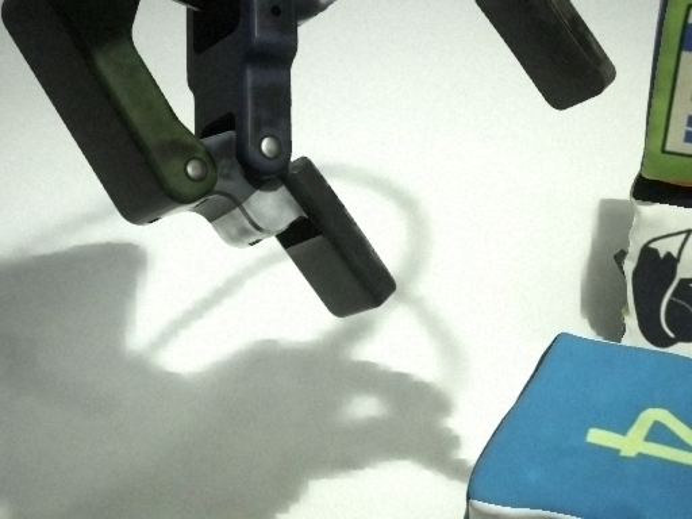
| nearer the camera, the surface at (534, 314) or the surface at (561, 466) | the surface at (561, 466) |
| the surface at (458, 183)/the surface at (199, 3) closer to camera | the surface at (199, 3) |
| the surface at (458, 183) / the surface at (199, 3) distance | 13.3 inches |
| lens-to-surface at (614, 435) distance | 16.7 inches |
